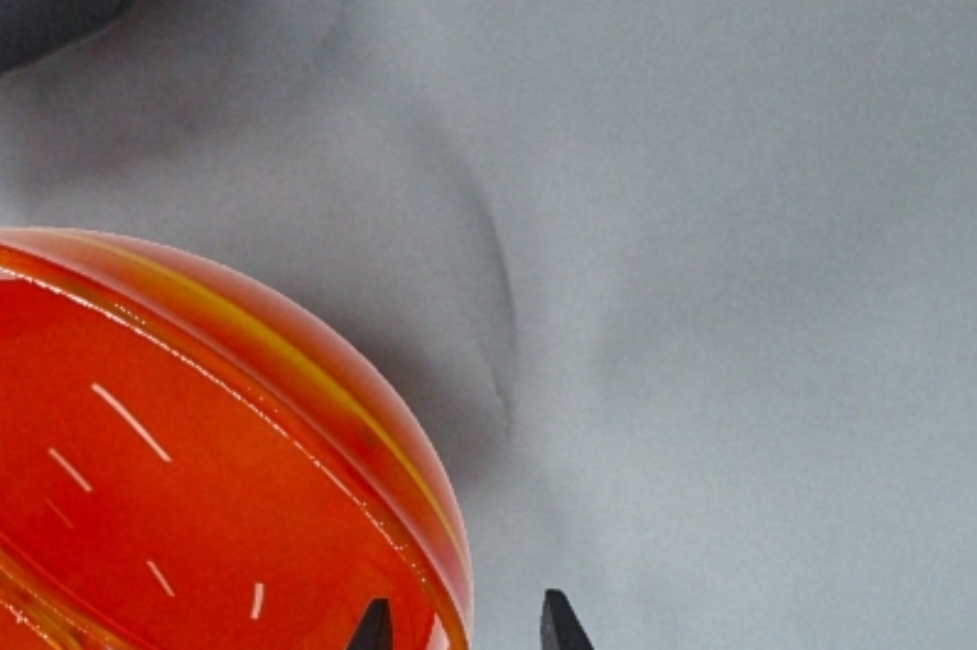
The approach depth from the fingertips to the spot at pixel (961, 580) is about 1.0 cm.
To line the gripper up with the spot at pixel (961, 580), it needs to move 11.0 cm to the right.
